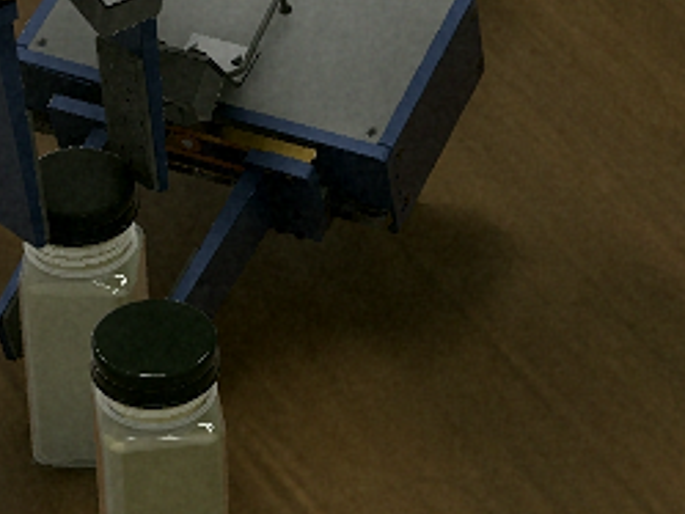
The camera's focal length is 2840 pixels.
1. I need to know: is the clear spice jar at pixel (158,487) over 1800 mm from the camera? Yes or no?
no
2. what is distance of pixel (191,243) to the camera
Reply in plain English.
Pixel (191,243) has a depth from the camera of 1106 mm.
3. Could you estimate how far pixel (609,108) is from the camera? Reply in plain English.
The z-distance from the camera to pixel (609,108) is 1178 mm.
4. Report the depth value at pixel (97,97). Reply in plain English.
The distance from the camera to pixel (97,97) comes out to 1040 mm.
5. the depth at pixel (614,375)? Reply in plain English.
Judging by eye, pixel (614,375) is 1044 mm from the camera.
